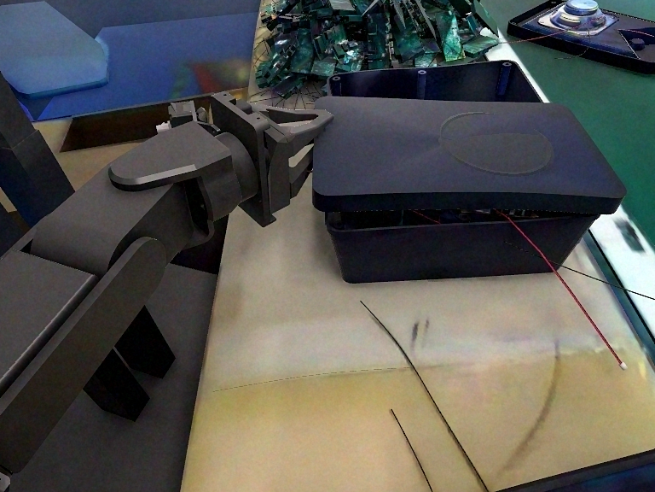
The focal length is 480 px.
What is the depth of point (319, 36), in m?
0.72
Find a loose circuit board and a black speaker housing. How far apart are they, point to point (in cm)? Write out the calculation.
Loose circuit board: at (486, 16), depth ~ 79.7 cm
Black speaker housing: at (374, 136), depth ~ 42.2 cm
Gap in the image plane ~ 36.1 cm
Depth gap = 79.7 - 42.2 = 37.5 cm
Total distance = sqrt(gap in the image plane**2 + depth gap**2) = sqrt(36.1**2 + 37.5**2) = 52.1 cm
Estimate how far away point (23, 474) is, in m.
0.86
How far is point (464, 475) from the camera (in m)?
0.35
